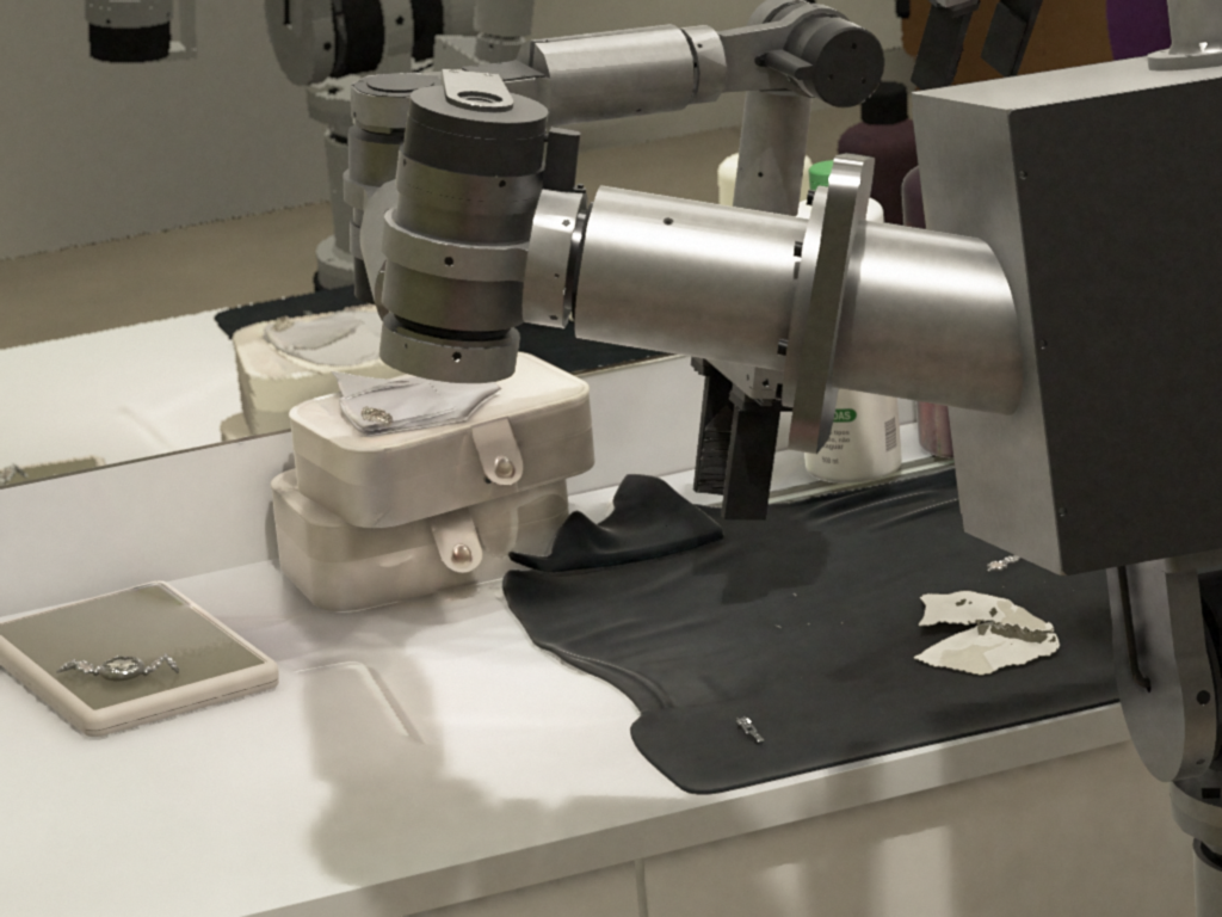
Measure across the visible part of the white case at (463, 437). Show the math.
Actual span ~ 20.0 cm
Endpoints: (296, 474), (590, 410)
Apparent span = sqrt((590 - 296)**2 + (474 - 410)**2) = 301 px
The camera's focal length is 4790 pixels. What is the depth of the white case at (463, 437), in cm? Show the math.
Distance from the camera = focal length * actual span / apparent span = 4790 * 20.0 / 301 = 318.3 cm
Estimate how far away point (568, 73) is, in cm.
286.7
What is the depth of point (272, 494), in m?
3.216
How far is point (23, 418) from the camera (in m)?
3.165
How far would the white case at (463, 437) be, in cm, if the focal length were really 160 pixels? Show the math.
Distance from the camera = focal length * actual span / apparent span = 160 * 20.0 / 301 = 10.6 cm
